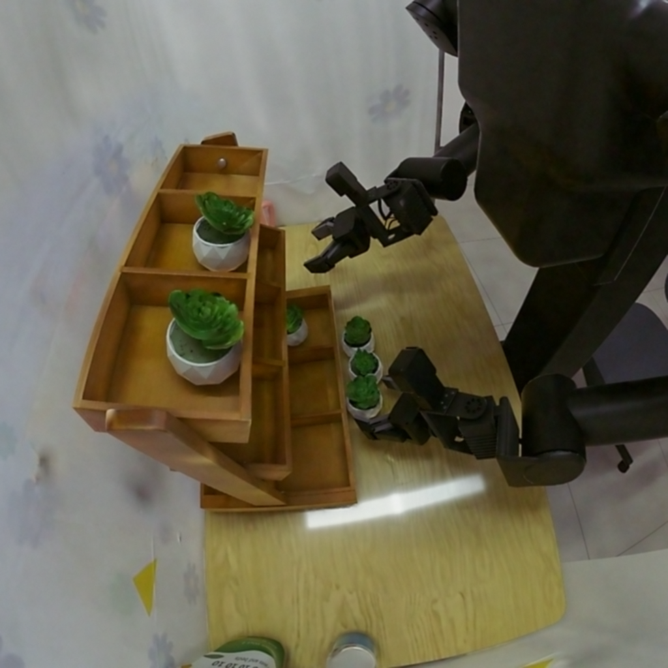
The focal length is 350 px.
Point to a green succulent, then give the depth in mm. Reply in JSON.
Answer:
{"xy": [227, 249], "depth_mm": 318}

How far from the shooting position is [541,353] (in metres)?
0.646

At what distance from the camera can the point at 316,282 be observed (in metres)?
0.803

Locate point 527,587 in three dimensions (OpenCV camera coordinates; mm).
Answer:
(313, 410, 396)

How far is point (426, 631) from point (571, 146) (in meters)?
0.638

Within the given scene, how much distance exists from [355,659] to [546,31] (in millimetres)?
693

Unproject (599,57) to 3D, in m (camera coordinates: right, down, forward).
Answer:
(0.187, -0.195, 0.136)

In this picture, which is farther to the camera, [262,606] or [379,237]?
[379,237]

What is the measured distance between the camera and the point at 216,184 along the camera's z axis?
44.5 centimetres

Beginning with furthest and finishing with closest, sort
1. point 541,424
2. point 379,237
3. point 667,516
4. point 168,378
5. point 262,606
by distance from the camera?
point 667,516
point 379,237
point 262,606
point 541,424
point 168,378

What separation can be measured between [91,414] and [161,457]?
66mm

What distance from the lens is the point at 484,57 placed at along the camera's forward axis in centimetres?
25.8

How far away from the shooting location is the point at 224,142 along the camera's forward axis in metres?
0.429

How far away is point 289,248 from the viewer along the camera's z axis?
0.883m

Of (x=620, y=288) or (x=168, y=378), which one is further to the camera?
(x=620, y=288)

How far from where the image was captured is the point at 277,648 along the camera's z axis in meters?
0.370

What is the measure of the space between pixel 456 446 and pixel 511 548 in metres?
0.221

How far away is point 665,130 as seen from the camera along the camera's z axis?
0.350 feet
